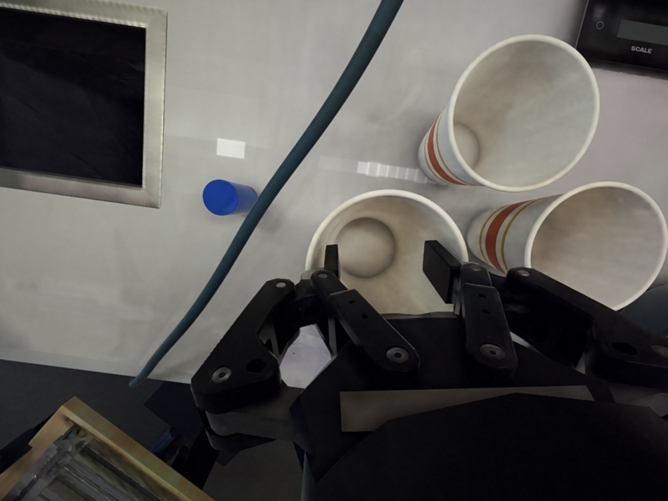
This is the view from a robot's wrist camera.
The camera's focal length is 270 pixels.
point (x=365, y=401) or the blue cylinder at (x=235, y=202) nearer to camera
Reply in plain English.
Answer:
Between point (x=365, y=401) and the blue cylinder at (x=235, y=202), the one that comes first in depth is point (x=365, y=401).
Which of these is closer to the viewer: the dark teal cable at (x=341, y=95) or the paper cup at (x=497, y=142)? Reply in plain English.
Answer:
Comparing the dark teal cable at (x=341, y=95) with the paper cup at (x=497, y=142), the nearer to the camera is the dark teal cable.
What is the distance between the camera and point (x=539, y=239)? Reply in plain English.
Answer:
Looking through the camera, point (x=539, y=239) is about 26.5 centimeters away.
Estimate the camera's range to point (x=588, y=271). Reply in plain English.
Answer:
From the viewpoint of this photo, point (x=588, y=271) is 21.2 centimeters away.
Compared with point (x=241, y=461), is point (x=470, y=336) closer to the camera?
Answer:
yep
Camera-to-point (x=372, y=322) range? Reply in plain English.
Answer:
From the look of it, point (x=372, y=322) is 8.5 centimeters from the camera.
